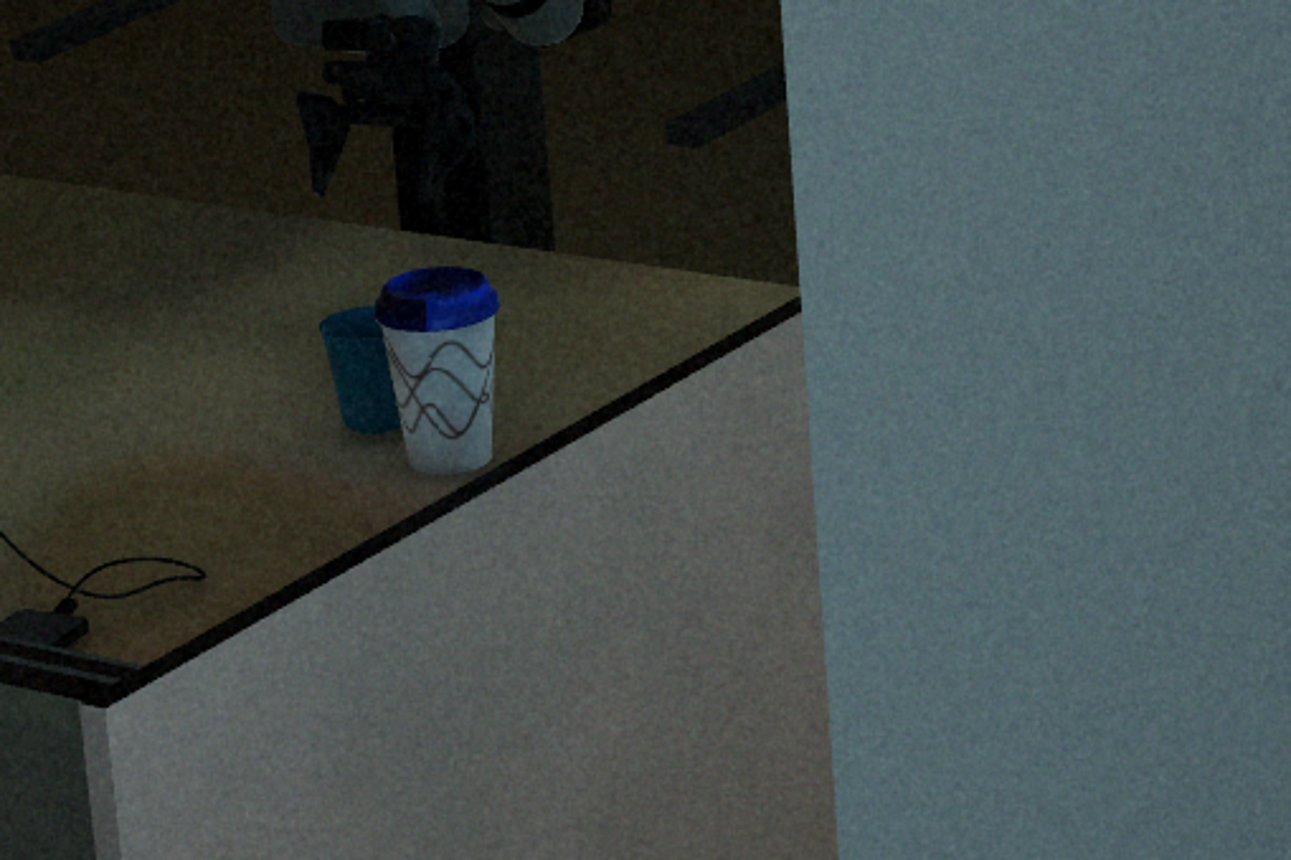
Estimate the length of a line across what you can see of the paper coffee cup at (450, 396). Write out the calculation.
Actual span: about 7.3 cm
Endpoints: (396, 401), (491, 393)
Apparent span = sqrt((491 - 396)^2 + (401 - 393)^2) = 95 px
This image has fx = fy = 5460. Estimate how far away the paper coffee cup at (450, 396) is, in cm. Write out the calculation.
Depth = focal length * actual span / apparent span = 5460 * 7.3 / 95 = 419.6 cm
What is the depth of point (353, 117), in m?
4.335
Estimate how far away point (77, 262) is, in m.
4.736
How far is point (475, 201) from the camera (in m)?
4.932
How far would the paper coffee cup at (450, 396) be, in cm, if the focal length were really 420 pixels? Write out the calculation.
Depth = focal length * actual span / apparent span = 420 * 7.3 / 95 = 32.3 cm
